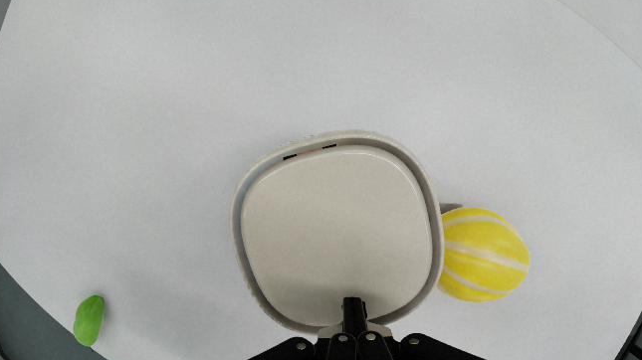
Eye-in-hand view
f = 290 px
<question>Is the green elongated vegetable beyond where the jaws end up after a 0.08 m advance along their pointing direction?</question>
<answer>yes</answer>
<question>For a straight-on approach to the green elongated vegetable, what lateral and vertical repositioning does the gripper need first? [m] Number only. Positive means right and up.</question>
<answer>-0.392, -0.164</answer>
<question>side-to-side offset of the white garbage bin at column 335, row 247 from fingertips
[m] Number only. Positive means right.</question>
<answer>-0.009</answer>
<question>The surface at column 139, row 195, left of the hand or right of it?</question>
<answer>left</answer>
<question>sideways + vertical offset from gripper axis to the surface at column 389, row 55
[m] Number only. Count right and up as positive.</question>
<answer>0.048, 0.196</answer>
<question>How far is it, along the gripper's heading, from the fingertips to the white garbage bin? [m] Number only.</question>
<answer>0.010</answer>
